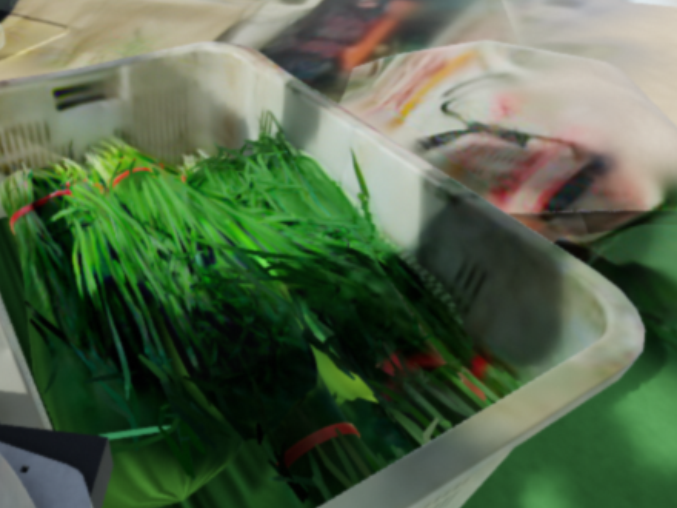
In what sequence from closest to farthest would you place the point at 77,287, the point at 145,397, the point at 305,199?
1. the point at 145,397
2. the point at 77,287
3. the point at 305,199

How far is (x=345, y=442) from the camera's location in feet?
1.609

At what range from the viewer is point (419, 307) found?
2.138ft

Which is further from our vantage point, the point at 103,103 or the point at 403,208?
the point at 103,103

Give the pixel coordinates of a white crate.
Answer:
[520,330]

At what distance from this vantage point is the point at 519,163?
122.3cm

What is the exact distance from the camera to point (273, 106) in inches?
30.39

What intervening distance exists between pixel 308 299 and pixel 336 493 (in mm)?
198

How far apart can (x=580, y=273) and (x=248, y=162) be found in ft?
1.279

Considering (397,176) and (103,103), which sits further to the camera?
(103,103)

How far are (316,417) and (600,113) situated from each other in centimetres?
111.7

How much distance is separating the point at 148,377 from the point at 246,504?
14.5cm

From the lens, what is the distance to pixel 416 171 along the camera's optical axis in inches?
24.35

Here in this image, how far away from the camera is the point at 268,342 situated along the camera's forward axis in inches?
21.22

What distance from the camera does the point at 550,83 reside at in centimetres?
141.5

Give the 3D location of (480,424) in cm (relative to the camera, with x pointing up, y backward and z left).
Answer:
(-10.9, -39.4, -8.7)

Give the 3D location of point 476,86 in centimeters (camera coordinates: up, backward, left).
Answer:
(37.7, -132.6, -29.4)

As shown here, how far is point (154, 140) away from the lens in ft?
2.695
